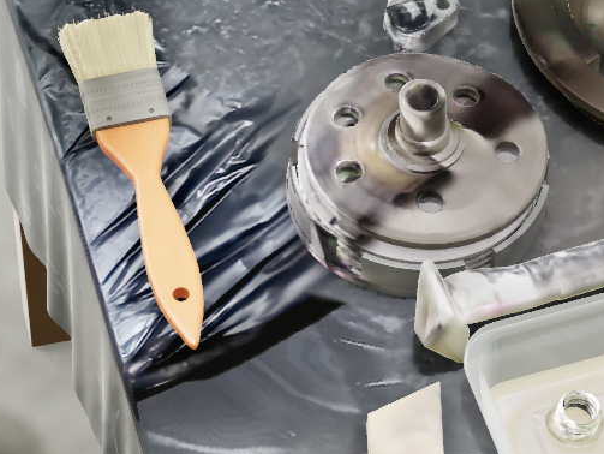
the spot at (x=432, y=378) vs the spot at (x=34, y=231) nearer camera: the spot at (x=432, y=378)
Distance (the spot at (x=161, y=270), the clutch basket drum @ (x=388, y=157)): 11 cm
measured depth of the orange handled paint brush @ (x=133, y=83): 124 cm
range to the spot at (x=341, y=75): 123 cm
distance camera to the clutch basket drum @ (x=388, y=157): 119 cm
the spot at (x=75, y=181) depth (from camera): 122 cm
